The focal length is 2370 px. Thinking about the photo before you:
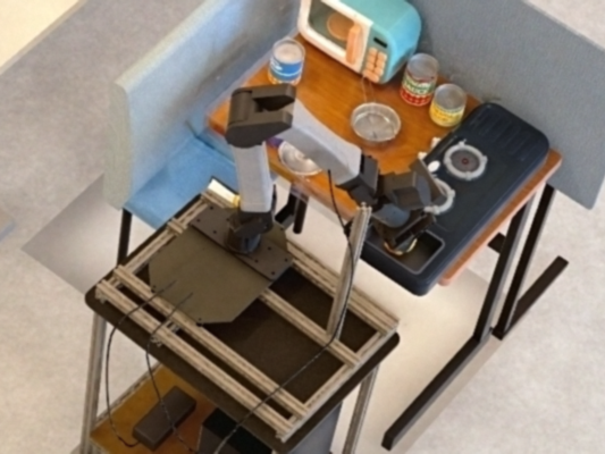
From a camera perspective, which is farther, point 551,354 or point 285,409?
point 551,354

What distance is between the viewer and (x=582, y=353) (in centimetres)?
528.6

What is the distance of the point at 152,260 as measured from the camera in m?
4.434

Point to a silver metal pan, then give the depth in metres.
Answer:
(378, 122), 4.706 metres

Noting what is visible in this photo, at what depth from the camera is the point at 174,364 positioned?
4363 millimetres

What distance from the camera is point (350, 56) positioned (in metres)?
4.723

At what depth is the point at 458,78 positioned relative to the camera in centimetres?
478.7

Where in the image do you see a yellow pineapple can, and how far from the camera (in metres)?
(442,102), 4.695 metres

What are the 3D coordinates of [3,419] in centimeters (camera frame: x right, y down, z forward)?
(-63.0, 40.6, 499.5)

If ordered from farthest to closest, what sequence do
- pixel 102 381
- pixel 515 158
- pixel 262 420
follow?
pixel 102 381 > pixel 515 158 > pixel 262 420

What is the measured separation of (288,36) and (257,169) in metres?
0.528

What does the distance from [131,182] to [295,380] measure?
0.613 m

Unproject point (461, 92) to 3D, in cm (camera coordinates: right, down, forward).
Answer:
(31.6, -26.8, 471.4)

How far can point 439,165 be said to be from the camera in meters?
4.610

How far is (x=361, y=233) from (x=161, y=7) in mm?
1749

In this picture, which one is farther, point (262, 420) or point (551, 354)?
point (551, 354)

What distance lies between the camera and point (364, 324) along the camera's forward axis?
176.06 inches

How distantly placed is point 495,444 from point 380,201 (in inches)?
39.57

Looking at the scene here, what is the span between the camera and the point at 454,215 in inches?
178.86
